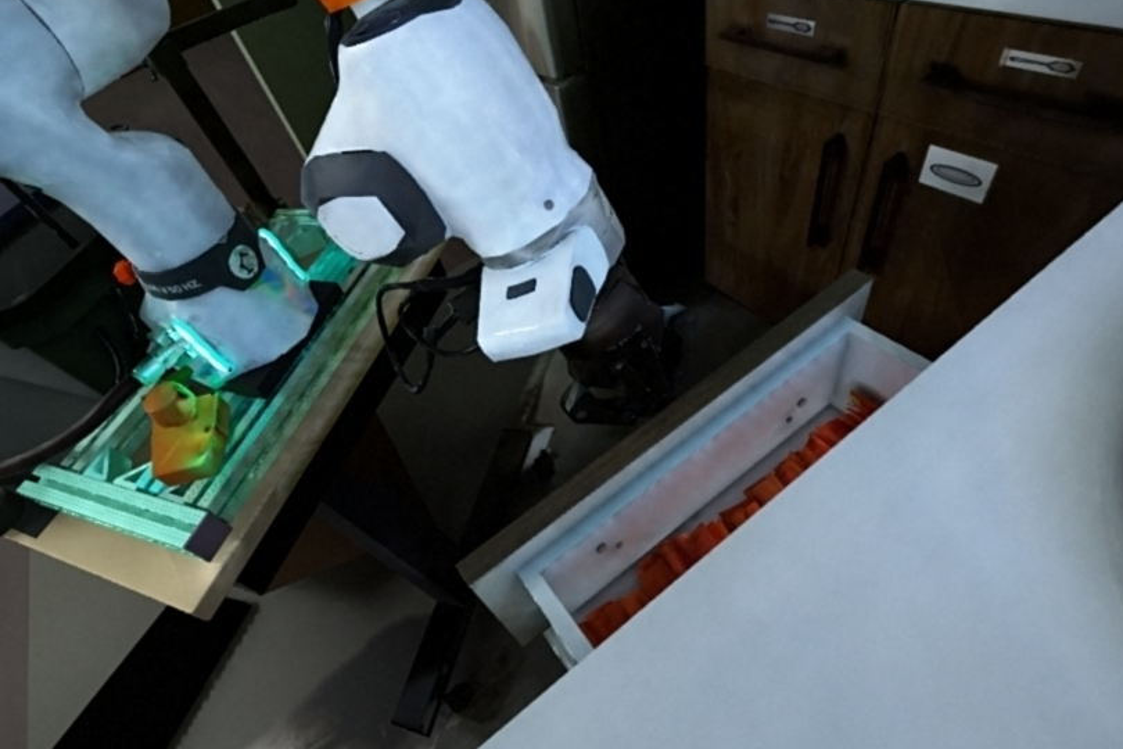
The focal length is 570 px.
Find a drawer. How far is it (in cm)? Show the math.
Location: (1087, 110)
Opposite edges: (1049, 160), (1069, 22)
Span in the image = √((1069 - 1049)² + (160 - 22)²) = 139 px
Real span ≈ 15.7 cm
Distance = focal length × real span / span in the image = 570 × 15.7 / 139 = 64.4 cm
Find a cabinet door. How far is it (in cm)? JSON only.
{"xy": [795, 142], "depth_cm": 102.4}
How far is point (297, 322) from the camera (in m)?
0.653
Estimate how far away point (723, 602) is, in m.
0.302
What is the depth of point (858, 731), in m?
0.256
